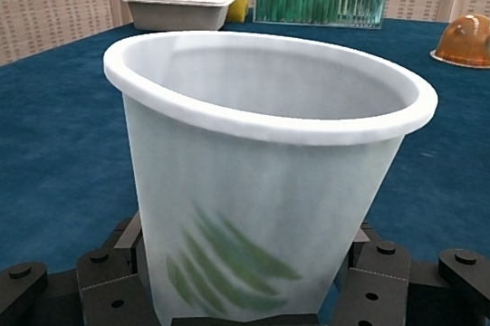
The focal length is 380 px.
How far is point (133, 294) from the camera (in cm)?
7.8
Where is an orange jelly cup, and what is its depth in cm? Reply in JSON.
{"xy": [470, 40], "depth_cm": 49.2}
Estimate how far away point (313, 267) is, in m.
0.082
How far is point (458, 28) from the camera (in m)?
0.503
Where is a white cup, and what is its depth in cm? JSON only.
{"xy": [242, 148], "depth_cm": 6.1}
